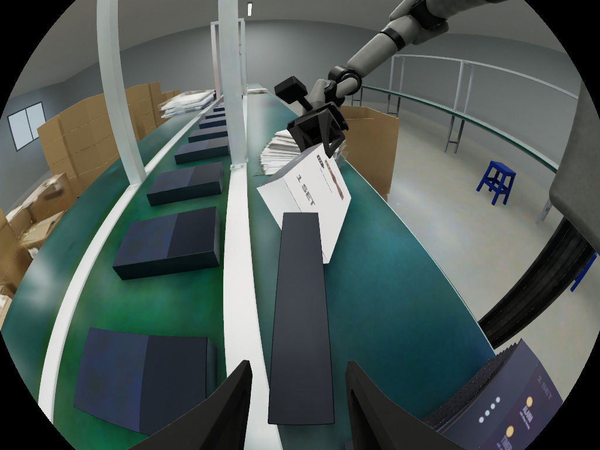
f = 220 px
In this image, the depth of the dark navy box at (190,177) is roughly 17.2 inches.
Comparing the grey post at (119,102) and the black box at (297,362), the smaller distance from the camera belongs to the black box.
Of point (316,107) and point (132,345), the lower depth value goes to point (132,345).
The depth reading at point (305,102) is 13.9 inches.
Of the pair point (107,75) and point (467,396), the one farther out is point (107,75).
